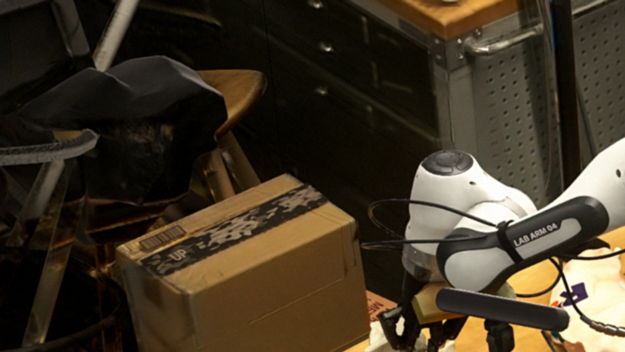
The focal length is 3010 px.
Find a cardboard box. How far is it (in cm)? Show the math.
Pixel: (295, 265)
Opposite edges: (138, 346), (359, 249)
Apparent size = √((359 − 138)² + (346 − 249)²) = 241 px
Actual size ≈ 40.8 cm
Depth = focal length × actual size / apparent size = 3010 × 40.8 / 241 = 509.6 cm
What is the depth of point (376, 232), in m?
5.726
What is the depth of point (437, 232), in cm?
410.4
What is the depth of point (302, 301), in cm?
495.5
